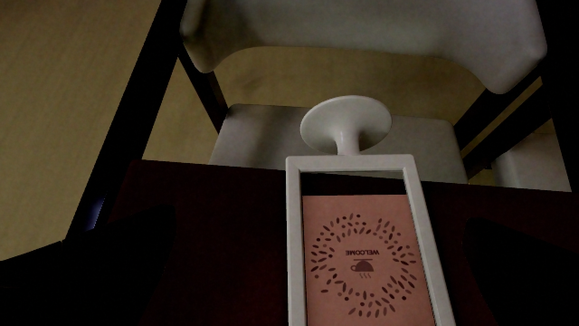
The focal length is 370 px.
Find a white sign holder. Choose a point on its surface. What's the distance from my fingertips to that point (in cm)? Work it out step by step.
Where the fingertips would meet: pixel (319, 227), depth ≈ 11.0 cm
White sign holder: pixel (349, 224), depth ≈ 30.2 cm
Forward = object depth - fingertip depth = 30.2 - 11.0 = 19.2 cm
Right of the fingertips ≈ 4.1 cm
Down from the fingertips ≈ 3.1 cm
Straight-line distance = √(forward² + right² + down²) = √(19.2² + 4.1² + 3.1²) = 19.9 cm
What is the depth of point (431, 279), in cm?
27.4
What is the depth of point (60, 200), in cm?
118.7
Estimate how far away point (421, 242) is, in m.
0.29
